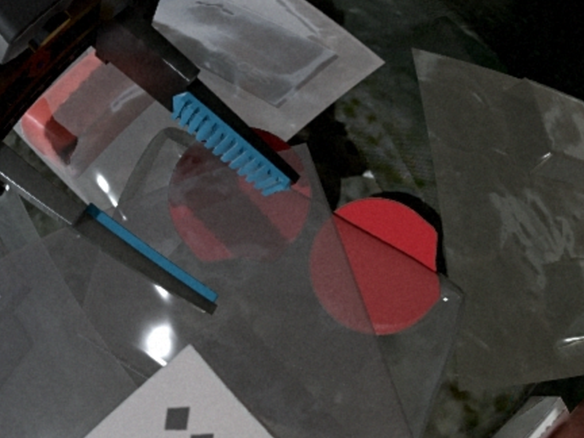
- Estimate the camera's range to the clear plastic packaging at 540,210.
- approximately 0.225 m
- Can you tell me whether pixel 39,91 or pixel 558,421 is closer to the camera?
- pixel 39,91
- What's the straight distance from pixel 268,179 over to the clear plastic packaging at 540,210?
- approximately 0.199 m
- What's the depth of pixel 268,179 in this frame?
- approximately 0.132 m
